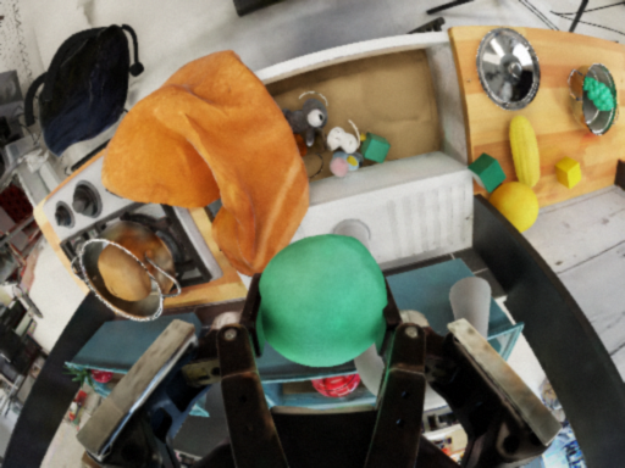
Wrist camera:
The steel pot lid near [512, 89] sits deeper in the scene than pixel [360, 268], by 11.0 cm.
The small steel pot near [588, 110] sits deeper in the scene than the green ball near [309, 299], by 10.7 cm.
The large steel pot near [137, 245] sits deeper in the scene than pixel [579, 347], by 13.3 cm.
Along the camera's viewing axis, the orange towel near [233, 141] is 26.1 cm out.
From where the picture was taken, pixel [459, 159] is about 30.2 cm away.
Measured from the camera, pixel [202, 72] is 25.6 cm away.
